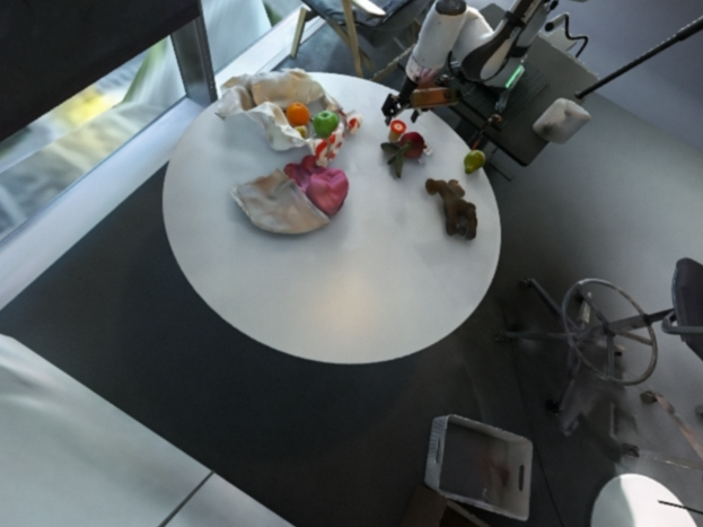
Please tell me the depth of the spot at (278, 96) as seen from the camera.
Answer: 1027 mm
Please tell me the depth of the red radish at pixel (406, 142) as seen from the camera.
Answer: 1072 mm
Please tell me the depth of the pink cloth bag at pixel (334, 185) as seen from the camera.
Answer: 919 mm
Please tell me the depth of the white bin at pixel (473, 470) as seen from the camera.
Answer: 1493 mm
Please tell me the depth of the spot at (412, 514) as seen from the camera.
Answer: 1320 mm
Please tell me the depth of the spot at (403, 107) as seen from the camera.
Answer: 993 mm
